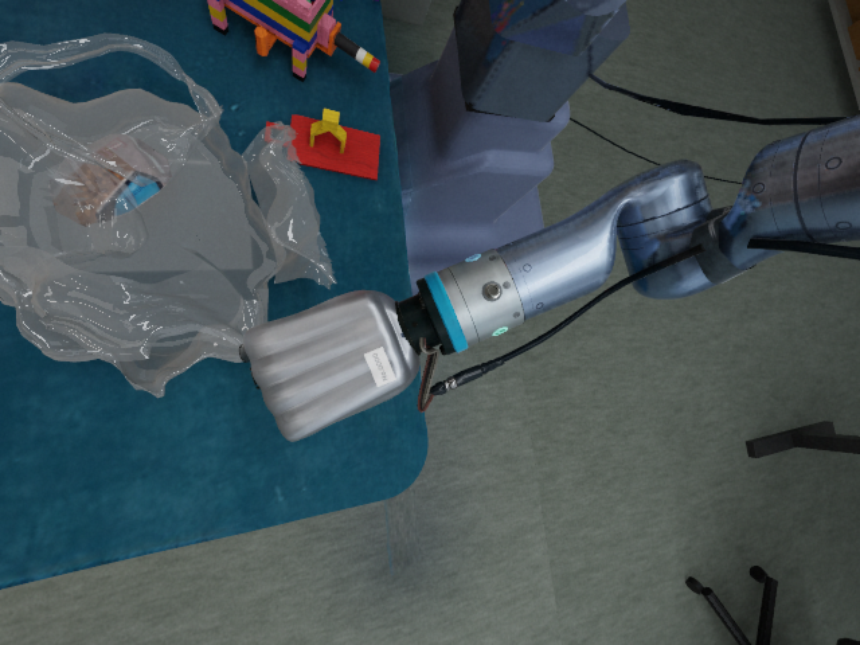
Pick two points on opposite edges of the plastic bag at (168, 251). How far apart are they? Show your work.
True size ≈ 33.4 cm
Edge pixels: (168, 52), (168, 380)
Size in pixels = 380 − 52 = 328 px
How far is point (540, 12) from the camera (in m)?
0.420
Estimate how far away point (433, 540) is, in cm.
124.1
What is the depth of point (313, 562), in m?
1.122
